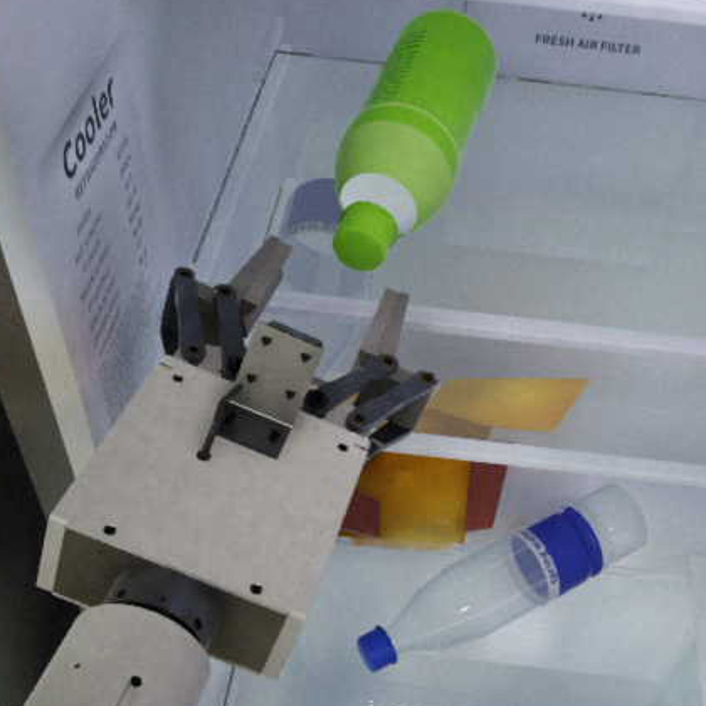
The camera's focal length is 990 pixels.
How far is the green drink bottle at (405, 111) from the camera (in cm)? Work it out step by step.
Physical span ≈ 6.5 cm
Edge pixels: (370, 95), (468, 142)
Apparent span = √((468 − 370)² + (142 − 95)²) = 109 px
Depth = focal length × physical span / apparent span = 990 × 6.5 / 109 = 59.0 cm
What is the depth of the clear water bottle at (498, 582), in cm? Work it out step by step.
Physical span ≈ 26.0 cm
Edge pixels: (391, 640), (640, 508)
Apparent span = √((640 − 391)² + (640 − 508)²) = 282 px
Depth = focal length × physical span / apparent span = 990 × 26.0 / 282 = 91.3 cm
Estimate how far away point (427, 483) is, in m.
0.901
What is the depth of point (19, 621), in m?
0.655
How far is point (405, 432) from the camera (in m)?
0.459
